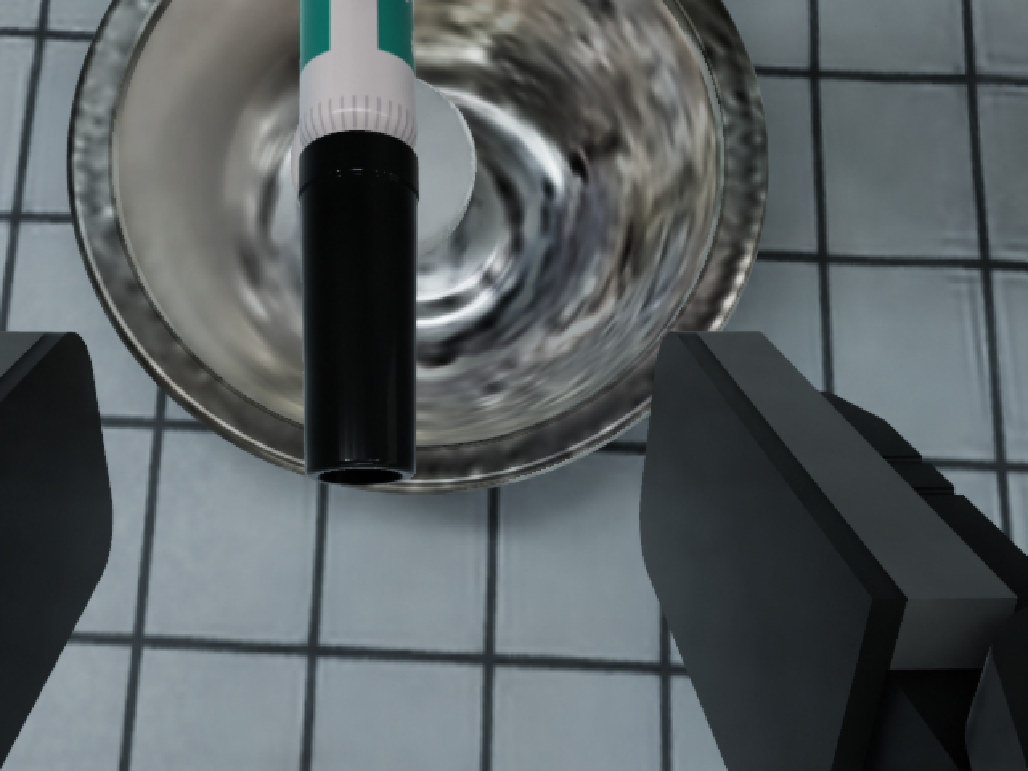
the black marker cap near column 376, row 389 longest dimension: 0.045 m
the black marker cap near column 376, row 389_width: 0.014 m
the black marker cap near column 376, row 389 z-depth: 0.114 m
